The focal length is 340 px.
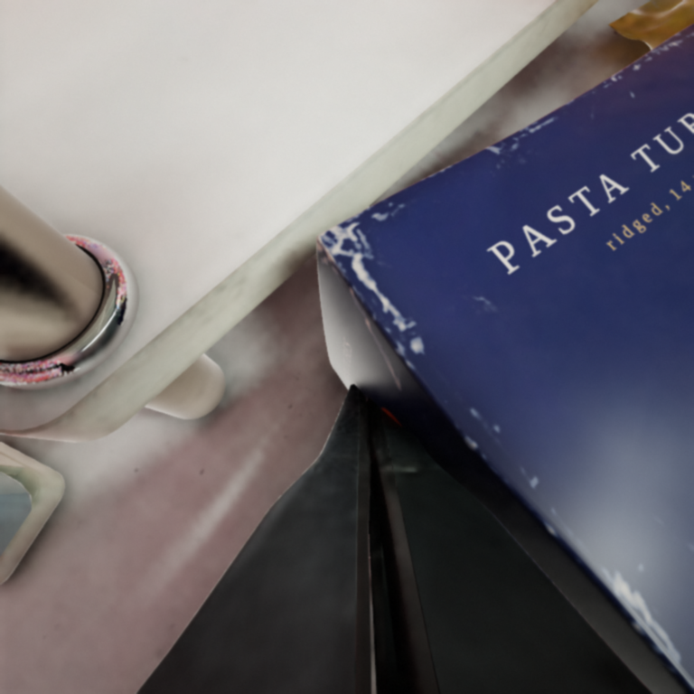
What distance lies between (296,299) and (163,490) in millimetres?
83

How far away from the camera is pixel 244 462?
0.12 m

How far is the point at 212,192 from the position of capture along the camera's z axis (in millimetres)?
76

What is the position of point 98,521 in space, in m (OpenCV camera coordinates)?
(-0.082, 0.057, 0.113)

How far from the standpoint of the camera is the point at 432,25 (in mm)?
96

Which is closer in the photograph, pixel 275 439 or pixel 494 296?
pixel 494 296

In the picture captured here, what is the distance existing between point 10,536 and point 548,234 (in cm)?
15.9

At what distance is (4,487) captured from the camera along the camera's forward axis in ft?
0.31

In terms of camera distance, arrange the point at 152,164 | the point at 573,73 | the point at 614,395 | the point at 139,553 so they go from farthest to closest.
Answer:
the point at 573,73 → the point at 139,553 → the point at 152,164 → the point at 614,395

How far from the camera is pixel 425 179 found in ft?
0.22

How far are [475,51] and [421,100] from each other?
0.082 ft

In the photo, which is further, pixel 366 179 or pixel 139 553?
pixel 139 553

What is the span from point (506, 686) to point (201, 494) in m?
0.11

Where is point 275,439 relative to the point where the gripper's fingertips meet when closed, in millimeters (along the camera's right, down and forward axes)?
(-30, 16, 26)

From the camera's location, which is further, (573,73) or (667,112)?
(573,73)

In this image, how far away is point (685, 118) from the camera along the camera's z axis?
8.1 centimetres

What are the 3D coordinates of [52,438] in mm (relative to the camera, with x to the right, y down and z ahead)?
(-56, 17, 65)

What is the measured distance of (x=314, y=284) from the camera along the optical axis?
5.62 inches

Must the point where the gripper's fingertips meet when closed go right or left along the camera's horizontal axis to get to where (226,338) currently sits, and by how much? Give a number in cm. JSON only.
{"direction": "left", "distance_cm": 5.2}

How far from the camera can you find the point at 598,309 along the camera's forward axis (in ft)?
0.20

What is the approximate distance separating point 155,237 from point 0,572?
4.48 inches

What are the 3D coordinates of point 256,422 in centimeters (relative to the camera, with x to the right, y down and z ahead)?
(-3.3, 2.7, 12.4)

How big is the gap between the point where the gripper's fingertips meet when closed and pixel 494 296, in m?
0.05

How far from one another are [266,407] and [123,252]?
71 millimetres

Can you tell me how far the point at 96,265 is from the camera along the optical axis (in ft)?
0.21

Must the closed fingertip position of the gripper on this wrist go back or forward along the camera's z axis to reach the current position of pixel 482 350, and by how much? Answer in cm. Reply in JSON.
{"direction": "back", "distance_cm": 3.9}

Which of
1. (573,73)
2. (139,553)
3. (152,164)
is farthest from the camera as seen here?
(573,73)
